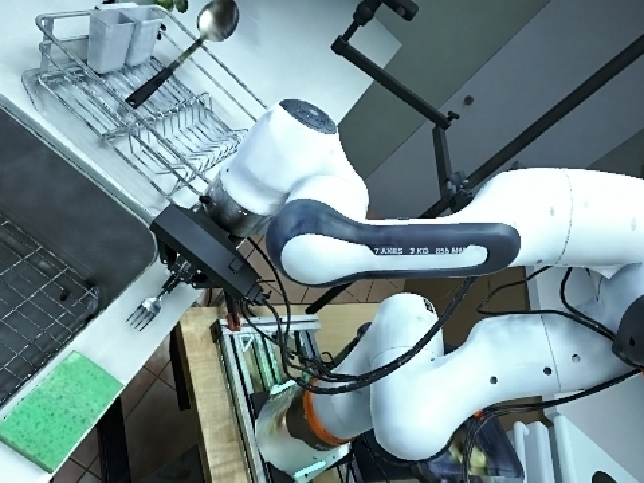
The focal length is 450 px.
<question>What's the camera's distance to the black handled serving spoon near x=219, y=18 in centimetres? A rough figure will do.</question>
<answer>About 95 centimetres.</answer>
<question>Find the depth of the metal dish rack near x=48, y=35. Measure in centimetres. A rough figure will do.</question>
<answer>About 67 centimetres.</answer>
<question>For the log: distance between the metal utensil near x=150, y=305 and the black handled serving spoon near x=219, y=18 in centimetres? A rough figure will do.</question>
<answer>About 64 centimetres.</answer>
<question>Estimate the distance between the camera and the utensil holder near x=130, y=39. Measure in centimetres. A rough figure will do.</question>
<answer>About 85 centimetres.</answer>
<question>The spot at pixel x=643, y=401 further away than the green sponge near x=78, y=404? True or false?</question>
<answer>True.</answer>
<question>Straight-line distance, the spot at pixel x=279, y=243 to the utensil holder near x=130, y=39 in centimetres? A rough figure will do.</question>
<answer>About 64 centimetres.</answer>
